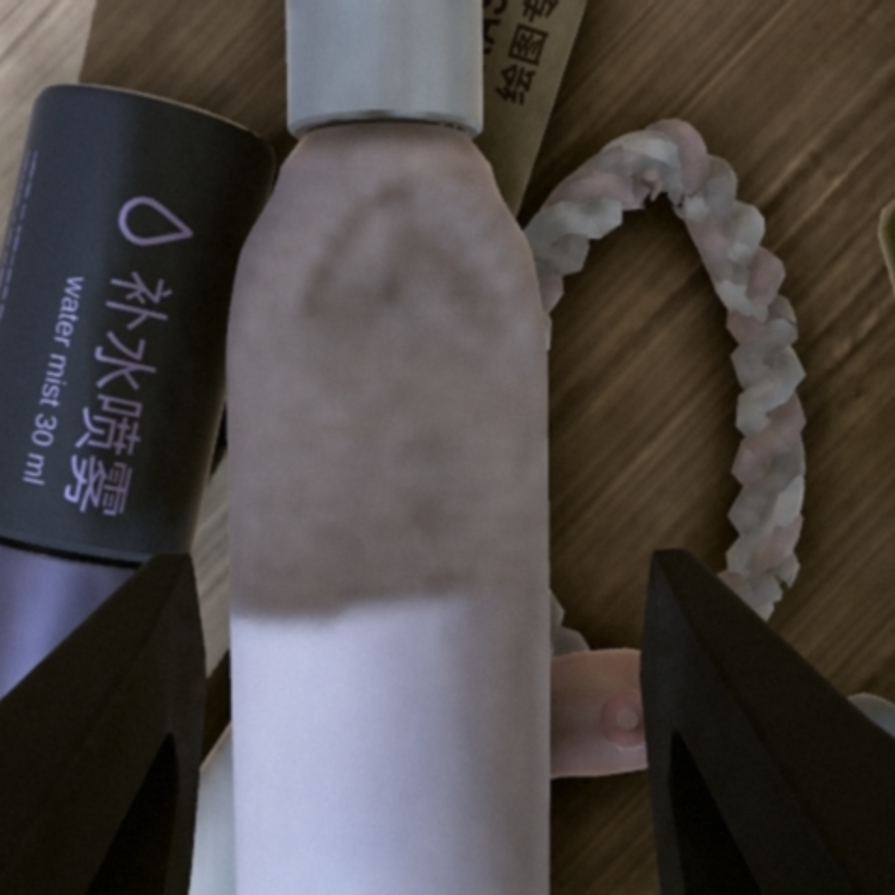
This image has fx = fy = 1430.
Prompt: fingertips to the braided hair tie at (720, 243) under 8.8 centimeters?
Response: Yes

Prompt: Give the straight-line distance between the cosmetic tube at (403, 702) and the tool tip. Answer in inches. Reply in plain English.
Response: The cosmetic tube at (403, 702) lies roughly 1.2 inches from the fingertips.

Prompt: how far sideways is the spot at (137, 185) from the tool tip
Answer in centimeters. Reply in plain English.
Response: The off-center distance of the spot at (137, 185) from the gripper centerline is 2.9 centimeters left.

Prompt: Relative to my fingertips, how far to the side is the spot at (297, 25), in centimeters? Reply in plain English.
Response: Relative to the jaws, the side-to-side position of the spot at (297, 25) is 1.2 centimeters left.

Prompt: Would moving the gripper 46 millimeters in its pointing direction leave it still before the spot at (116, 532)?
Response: No

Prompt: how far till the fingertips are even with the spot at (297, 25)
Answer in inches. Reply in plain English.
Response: The spot at (297, 25) lies ahead of the gripper tips, along the gripper axis, by 1.9 inches.

